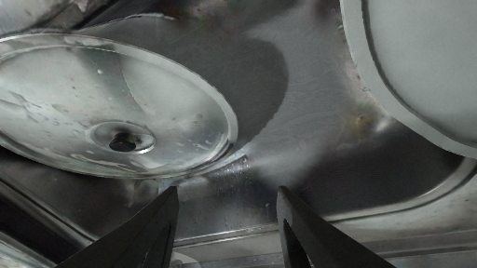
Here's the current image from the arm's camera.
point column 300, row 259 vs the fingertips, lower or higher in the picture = lower
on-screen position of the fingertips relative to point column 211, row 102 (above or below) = below
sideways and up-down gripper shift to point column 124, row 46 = 86 millimeters left, 53 millimeters up
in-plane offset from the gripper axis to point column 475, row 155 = 203 millimeters right, 27 millimeters down
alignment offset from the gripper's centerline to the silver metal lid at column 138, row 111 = 104 millimeters left, 22 millimeters down
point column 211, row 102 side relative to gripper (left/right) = left
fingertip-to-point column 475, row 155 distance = 216 millimeters
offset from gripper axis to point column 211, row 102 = 22 millimeters left, 17 millimeters down
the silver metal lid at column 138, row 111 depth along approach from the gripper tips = 159 millimeters
